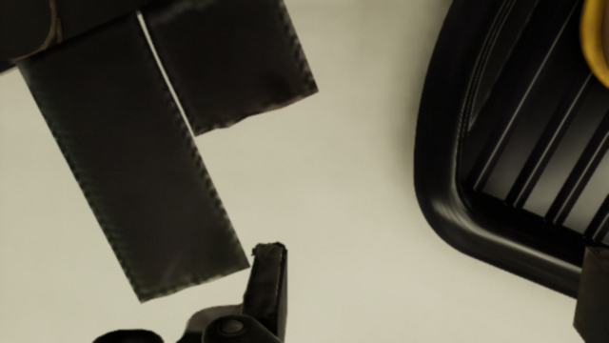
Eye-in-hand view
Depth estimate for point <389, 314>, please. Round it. 25cm
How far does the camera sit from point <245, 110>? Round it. 22cm
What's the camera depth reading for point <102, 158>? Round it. 23cm
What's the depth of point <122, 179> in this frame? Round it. 23cm
